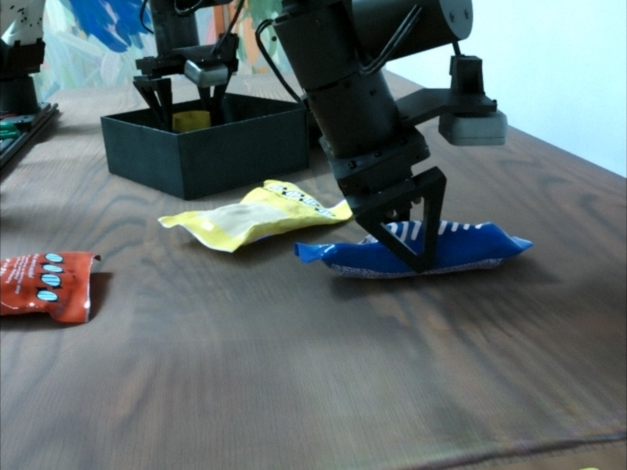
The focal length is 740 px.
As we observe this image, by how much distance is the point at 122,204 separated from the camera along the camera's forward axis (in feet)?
2.785

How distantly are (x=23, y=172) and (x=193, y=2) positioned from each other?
34.0 cm

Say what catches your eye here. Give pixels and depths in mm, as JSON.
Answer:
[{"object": "red candy bag", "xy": [27, 284], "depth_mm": 568}, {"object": "yellow candy bag", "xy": [267, 209], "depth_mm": 712}]

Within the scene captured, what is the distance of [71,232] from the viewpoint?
76.2cm

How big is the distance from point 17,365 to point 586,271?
0.430m

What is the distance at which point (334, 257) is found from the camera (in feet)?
1.865

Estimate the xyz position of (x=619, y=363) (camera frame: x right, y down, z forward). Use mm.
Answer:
(187, 79, 456)

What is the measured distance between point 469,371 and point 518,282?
144 mm

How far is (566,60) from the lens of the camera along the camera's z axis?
0.987 m

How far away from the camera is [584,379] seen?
1.451 feet

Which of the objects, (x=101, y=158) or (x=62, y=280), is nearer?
(x=62, y=280)

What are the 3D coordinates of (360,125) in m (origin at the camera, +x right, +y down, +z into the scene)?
(0.033, -0.075, 0.513)

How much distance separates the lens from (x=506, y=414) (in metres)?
0.413

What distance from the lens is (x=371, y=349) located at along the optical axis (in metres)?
0.493

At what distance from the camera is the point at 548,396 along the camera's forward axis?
42.7 centimetres

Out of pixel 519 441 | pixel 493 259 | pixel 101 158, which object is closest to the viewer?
pixel 519 441

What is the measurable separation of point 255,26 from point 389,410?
1.561 metres

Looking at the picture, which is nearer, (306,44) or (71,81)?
(306,44)
